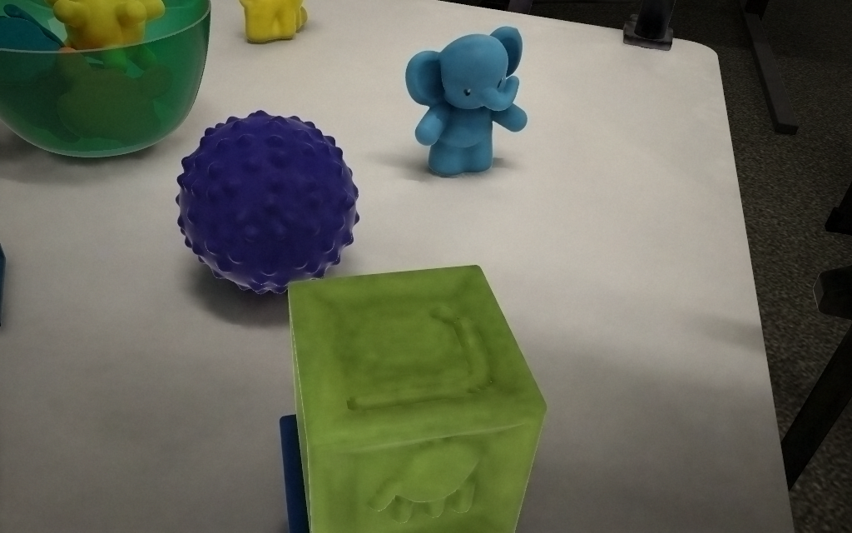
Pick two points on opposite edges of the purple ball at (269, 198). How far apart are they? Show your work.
Physical size ~ 8.1 cm
Edge pixels: (181, 232), (350, 169)
Size in pixels = sqrt((350 - 181)**2 + (232 - 169)**2) = 180 px
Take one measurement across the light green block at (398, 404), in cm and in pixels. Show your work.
Physical size ~ 5.5 cm
Edge pixels: (296, 412), (542, 395)
Size in pixels = sqrt((542 - 296)**2 + (412 - 395)**2) = 247 px
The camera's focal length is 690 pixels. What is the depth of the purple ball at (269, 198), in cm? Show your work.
Depth = focal length * physical size / size in pixels = 690 * 8.1 / 180 = 31.1 cm
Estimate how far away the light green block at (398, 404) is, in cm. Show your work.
Depth = focal length * physical size / size in pixels = 690 * 5.5 / 247 = 15.4 cm
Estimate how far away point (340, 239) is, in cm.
31.7
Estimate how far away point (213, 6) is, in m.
0.675
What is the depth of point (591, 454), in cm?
27.8
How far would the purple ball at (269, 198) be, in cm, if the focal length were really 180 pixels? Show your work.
Depth = focal length * physical size / size in pixels = 180 * 8.1 / 180 = 8.1 cm
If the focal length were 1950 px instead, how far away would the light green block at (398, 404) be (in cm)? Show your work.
Depth = focal length * physical size / size in pixels = 1950 * 5.5 / 247 = 43.4 cm
